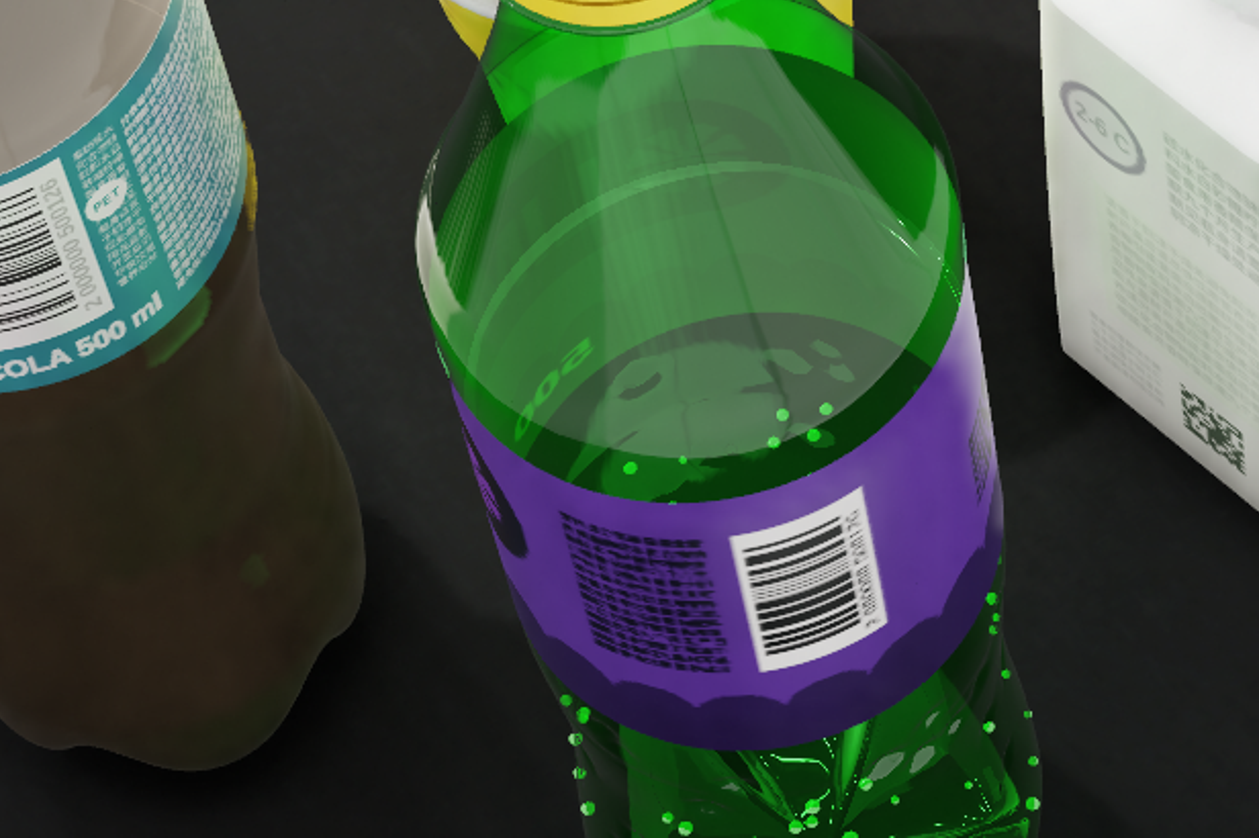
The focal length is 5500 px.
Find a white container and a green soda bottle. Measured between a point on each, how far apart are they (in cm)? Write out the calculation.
White container: at (1251, 256), depth ≈ 72.4 cm
Green soda bottle: at (687, 475), depth ≈ 60.5 cm
Gap across the image ≈ 7.2 cm
Depth gap = 72.4 - 60.5 = 11.9 cm
Distance = sqrt(gap across the image^2 + depth gap^2) = sqrt(7.2^2 + 11.9^2) = 13.9 cm
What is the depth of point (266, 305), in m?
0.82
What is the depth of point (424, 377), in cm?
80.9
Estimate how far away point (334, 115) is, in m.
0.84
